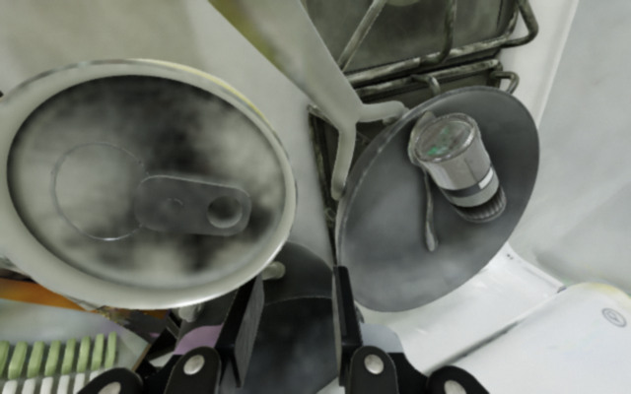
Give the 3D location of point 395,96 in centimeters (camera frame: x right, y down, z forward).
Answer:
(7.7, -9.6, 21.9)

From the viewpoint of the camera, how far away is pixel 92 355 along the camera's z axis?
16.3cm

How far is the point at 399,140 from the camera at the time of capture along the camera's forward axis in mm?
192

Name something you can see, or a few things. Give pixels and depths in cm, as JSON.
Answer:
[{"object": "spoon", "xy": [432, 241], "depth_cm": 25.9}, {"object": "cylindrical container", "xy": [454, 166], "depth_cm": 16.1}, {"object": "stove grate", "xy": [450, 31], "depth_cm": 16.8}]

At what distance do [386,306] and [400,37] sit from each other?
0.250 m

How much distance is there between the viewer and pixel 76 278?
4.9 centimetres

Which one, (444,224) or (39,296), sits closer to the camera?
(39,296)

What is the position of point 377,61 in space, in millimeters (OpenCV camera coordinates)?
(54, -118, 201)

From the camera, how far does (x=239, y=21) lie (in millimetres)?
67

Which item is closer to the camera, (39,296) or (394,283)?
(39,296)

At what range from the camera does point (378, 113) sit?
4.57 inches

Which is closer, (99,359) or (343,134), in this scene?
(343,134)

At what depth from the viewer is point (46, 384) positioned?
0.450 ft

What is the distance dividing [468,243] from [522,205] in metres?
0.063

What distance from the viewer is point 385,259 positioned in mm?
251

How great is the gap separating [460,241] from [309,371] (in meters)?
0.222

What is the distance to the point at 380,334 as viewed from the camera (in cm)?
7.4

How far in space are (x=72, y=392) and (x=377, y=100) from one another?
0.309 m
